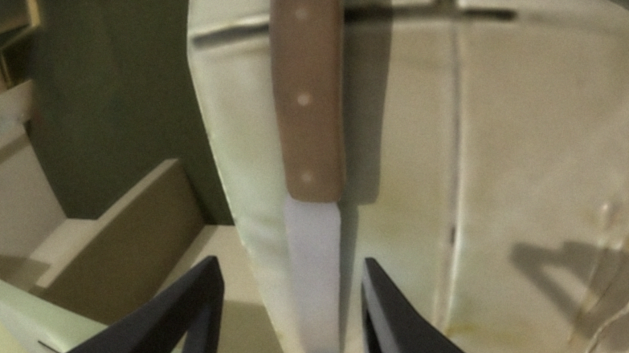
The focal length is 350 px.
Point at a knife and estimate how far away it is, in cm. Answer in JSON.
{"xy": [316, 156], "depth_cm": 16.5}
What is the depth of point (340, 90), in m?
0.149
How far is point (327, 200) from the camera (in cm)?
17.9
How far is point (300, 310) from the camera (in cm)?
25.5
